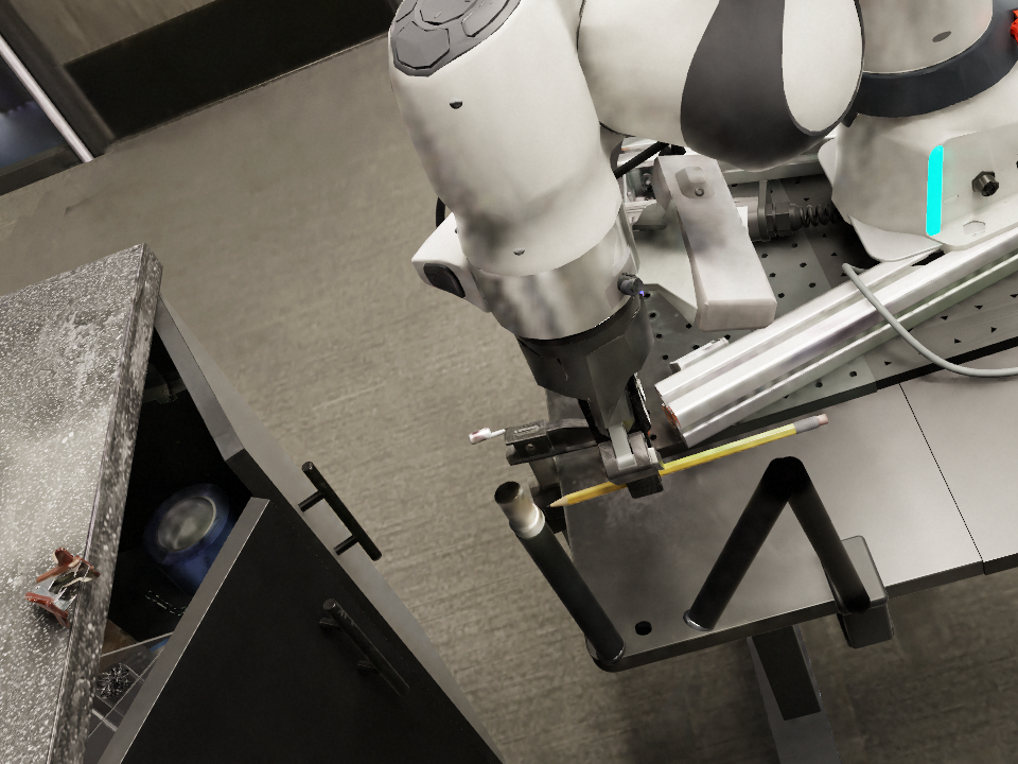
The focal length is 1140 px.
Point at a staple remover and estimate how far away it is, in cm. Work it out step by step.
Pixel: (56, 579)
Edge pixels: (47, 609), (81, 558)
Size in the image = sqrt((81 - 47)**2 + (609 - 558)**2) = 61 px
Actual size ~ 4.2 cm
Depth = focal length * actual size / size in the image = 1140 * 4.2 / 61 = 78.5 cm
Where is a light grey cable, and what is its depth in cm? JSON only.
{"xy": [853, 270], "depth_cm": 86.8}
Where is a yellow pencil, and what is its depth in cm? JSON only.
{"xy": [672, 465], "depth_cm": 74.2}
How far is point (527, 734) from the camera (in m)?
1.622
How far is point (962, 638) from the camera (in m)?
1.503
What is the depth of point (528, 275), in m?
0.564
